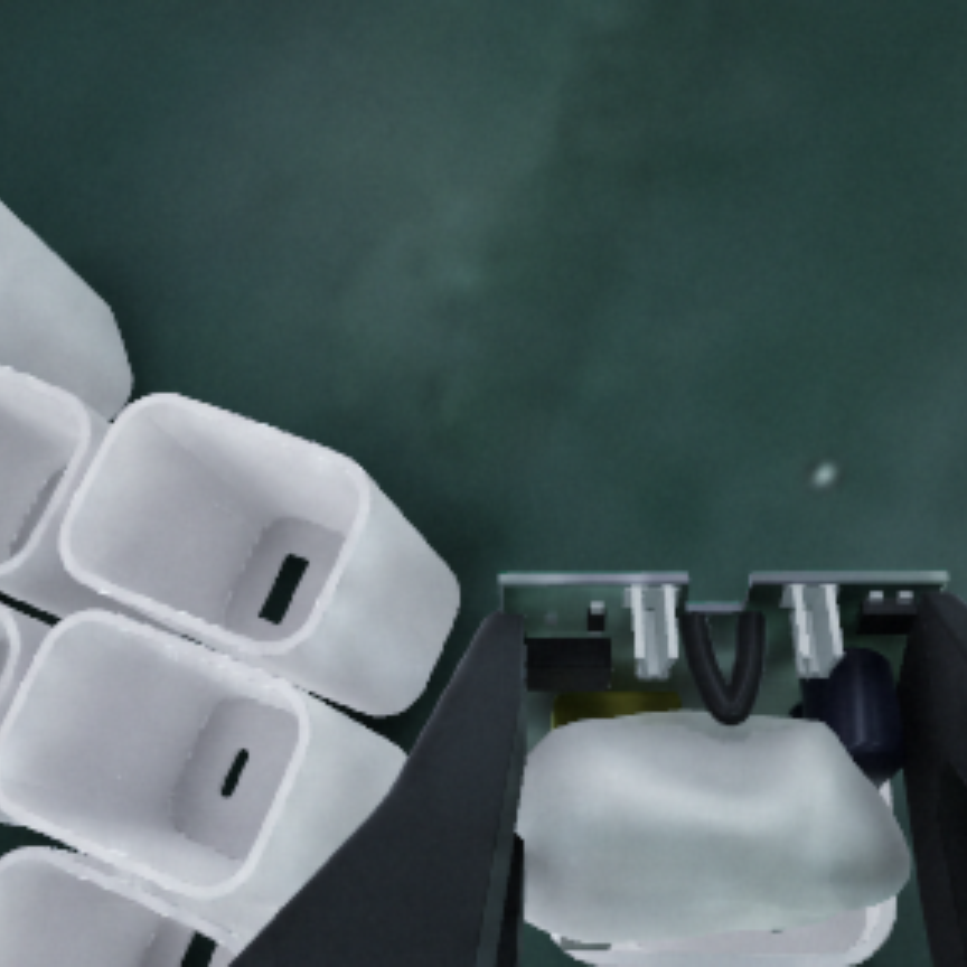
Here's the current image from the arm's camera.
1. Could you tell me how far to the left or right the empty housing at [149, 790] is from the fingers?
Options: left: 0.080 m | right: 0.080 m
left: 0.080 m
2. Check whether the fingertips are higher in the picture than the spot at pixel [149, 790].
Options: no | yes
yes
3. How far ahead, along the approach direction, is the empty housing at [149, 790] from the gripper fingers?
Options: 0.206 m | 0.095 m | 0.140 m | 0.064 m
0.064 m
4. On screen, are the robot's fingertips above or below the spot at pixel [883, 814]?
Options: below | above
above
